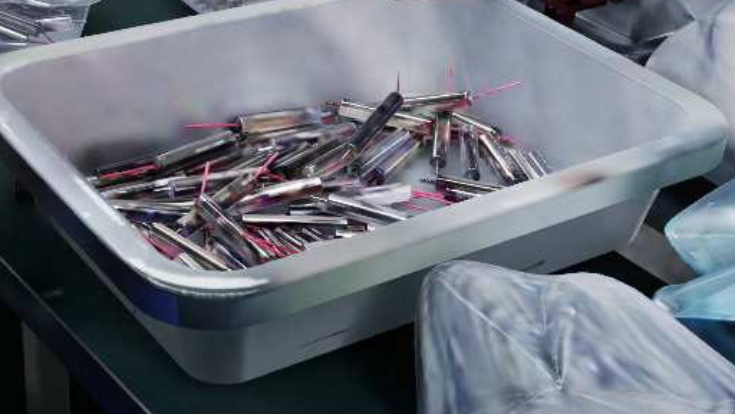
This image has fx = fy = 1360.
Of the point at 118,82 and the point at 6,151, the one sitting further away is the point at 118,82.
Relative to the camera, the silver cylinder at 313,187 sits at a depth of 31 inches.
In this image, the point at 239,79 is behind the point at 465,321 by roughly 10 inches.
The straight-line distance between the point at 2,319 and the silver cylinder at 313,187 is 49 inches.
From where the picture was taken, the point at 2,319 is about 76 inches away.
Between the point at 468,140 and the point at 12,406, the lens is nearest to the point at 468,140.
